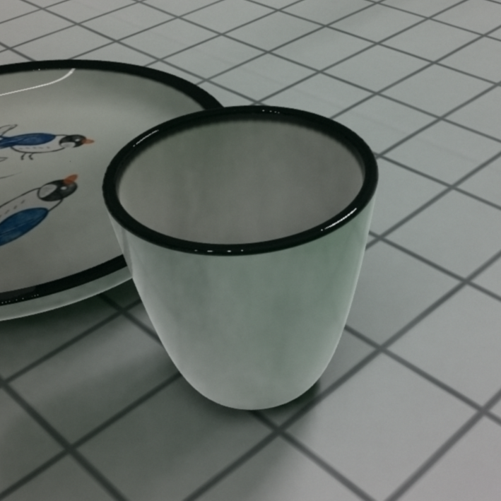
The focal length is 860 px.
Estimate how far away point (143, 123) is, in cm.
40.0
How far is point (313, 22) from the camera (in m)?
0.508
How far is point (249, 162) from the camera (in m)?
0.270
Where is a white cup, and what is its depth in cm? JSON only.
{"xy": [273, 275], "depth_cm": 21.1}
